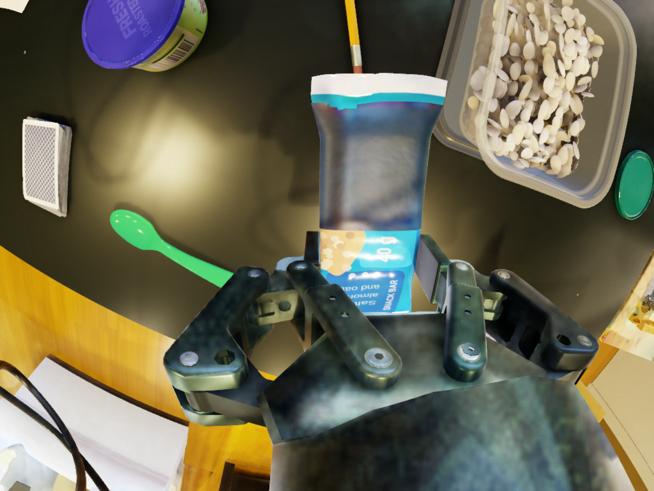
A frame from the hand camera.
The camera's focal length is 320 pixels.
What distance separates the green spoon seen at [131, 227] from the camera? approx. 26.8 centimeters
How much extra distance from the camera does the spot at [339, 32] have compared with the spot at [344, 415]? approx. 14.6 centimeters
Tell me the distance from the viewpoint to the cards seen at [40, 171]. approx. 22.6 centimeters
